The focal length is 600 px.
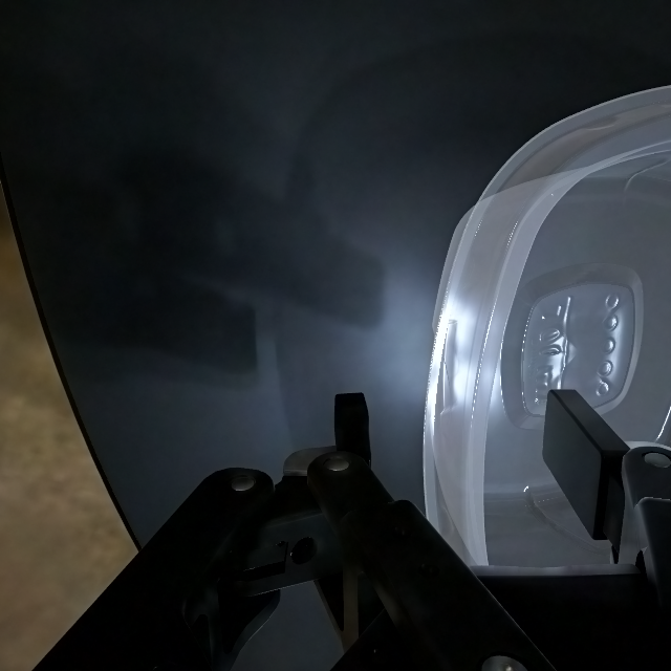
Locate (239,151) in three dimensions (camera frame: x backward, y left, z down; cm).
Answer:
(-16.9, 2.7, -5.1)

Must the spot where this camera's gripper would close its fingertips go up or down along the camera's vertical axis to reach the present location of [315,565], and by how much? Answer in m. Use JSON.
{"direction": "down", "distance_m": 0.021}

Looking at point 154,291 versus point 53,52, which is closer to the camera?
point 53,52

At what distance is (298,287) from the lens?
0.611 ft

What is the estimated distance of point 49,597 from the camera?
0.996 meters

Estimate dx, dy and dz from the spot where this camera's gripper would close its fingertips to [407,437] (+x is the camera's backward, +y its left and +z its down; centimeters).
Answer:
(-4.9, 0.6, 1.3)

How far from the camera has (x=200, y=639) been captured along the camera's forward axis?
9.6cm

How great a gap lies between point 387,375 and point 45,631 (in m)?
1.064

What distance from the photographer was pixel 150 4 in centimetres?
15.1

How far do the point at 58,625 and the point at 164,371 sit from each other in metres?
1.048

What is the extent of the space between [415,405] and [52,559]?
0.968 metres

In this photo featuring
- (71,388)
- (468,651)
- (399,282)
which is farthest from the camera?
(399,282)

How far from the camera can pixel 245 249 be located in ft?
0.581

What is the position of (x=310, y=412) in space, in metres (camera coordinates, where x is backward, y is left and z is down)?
(-0.200, 0.008, 0.026)

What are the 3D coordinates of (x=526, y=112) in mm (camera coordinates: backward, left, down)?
(-197, -62, -72)

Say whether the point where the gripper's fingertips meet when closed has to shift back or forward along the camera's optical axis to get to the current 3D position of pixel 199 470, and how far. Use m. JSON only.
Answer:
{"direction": "forward", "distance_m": 0.025}

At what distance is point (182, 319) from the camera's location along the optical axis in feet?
0.580

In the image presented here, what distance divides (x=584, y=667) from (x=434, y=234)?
0.469 feet

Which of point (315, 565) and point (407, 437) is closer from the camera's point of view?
point (315, 565)

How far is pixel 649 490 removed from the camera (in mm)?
108

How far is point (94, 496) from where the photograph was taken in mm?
974

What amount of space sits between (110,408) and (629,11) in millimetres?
208

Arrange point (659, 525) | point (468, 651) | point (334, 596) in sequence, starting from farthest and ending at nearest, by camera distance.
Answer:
point (334, 596) → point (659, 525) → point (468, 651)

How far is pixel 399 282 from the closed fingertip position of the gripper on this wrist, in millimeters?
52

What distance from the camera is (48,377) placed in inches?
35.32

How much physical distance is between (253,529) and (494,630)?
0.167ft

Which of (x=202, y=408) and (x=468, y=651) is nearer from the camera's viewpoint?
(x=468, y=651)
